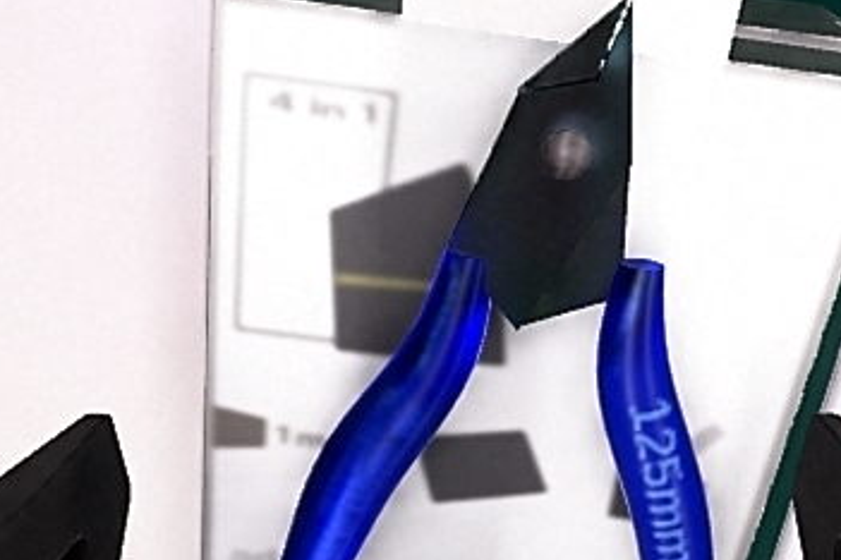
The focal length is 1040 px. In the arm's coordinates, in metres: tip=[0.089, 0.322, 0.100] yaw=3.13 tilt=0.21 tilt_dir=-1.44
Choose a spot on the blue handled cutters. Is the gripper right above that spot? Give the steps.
Blue handled cutters: pixel (557, 250)
Where the gripper would land: (467, 339)
Gap right in the image: about 0.013 m
Gap up in the image: about 0.014 m
Image right, in the arm's axes = (cos(yaw), sin(yaw)) = (cos(3.13), sin(3.13)) = (-1.000, 0.012)
Image up, in the arm's axes = (-sin(yaw), cos(yaw)) = (-0.012, -1.000)
Move = gap right * image right + gap up * image up = 0.013 * (-1.000, 0.012) + 0.014 * (-0.012, -1.000) = (-0.013, -0.014) m
Target = tip + move = (0.089, 0.322) + (-0.013, -0.014) = (0.076, 0.308) m
Length of the move = sqrt((-0.013)^2 + (-0.014)^2) = 0.019 m
Lined up (within 0.02 m)? 0.019 < 0.02, so yes
